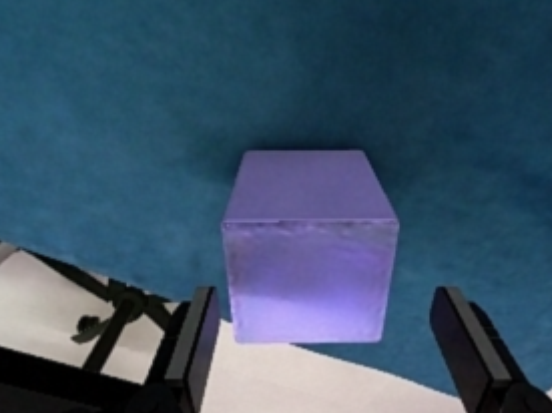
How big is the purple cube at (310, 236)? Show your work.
Physical size ≈ 9.5 cm
Endpoints: (310, 150), (310, 342)
Size in the image = 342 - 150 = 192 px
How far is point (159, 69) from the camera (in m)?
0.174
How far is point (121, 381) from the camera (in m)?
0.721
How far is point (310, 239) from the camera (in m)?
0.130
